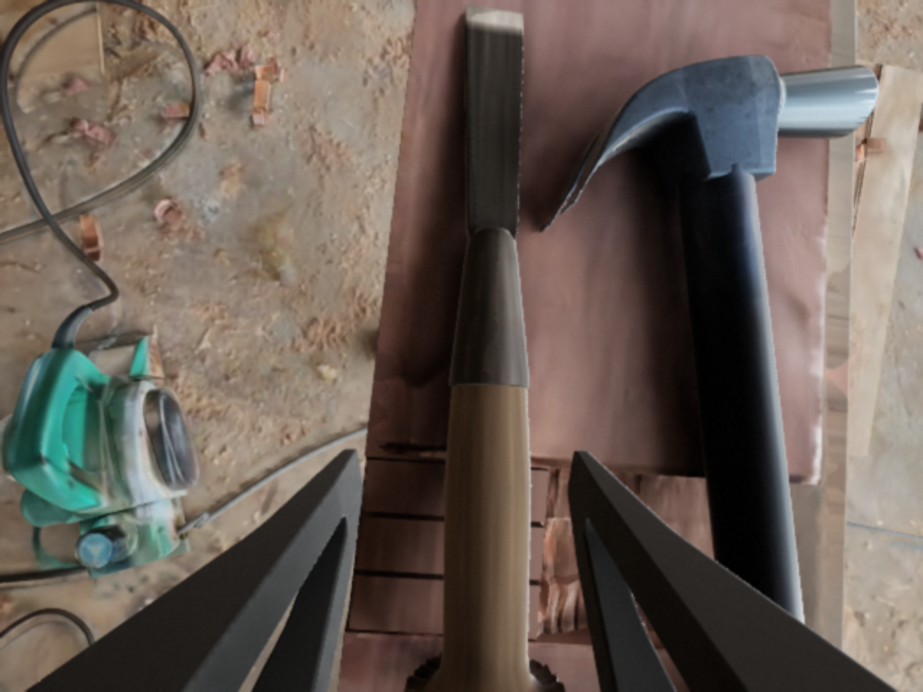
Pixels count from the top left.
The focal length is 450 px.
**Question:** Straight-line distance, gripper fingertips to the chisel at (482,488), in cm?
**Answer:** approx. 2.4 centimeters

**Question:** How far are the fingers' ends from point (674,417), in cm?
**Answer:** approx. 10.2 centimeters

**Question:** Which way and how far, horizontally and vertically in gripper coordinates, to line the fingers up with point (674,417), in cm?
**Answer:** 7.9 centimeters right, 3.1 centimeters down

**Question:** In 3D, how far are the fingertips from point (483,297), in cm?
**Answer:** approx. 5.6 centimeters

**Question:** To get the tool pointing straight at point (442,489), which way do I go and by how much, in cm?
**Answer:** 0.8 centimeters left, 4.3 centimeters down

